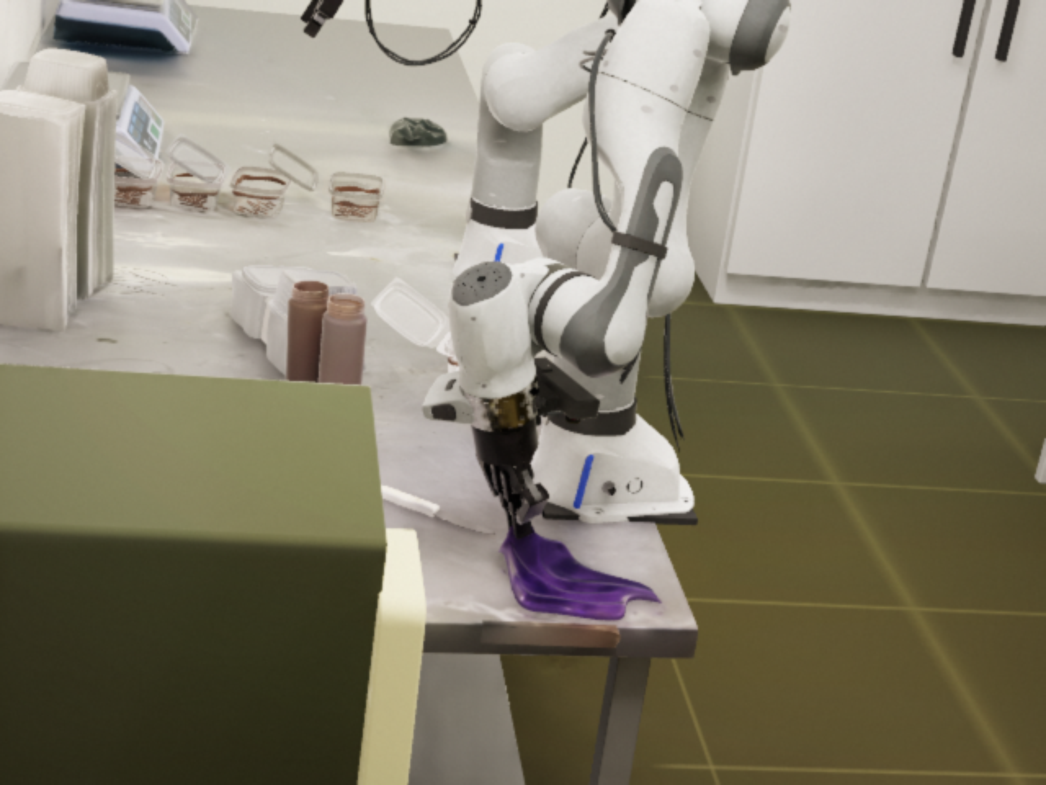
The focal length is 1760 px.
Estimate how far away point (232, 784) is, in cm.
126.0
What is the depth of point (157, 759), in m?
1.241
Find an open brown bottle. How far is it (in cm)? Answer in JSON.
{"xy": [335, 357], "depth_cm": 232.5}
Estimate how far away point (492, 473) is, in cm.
206.3
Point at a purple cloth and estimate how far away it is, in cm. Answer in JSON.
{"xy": [549, 587], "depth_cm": 206.0}
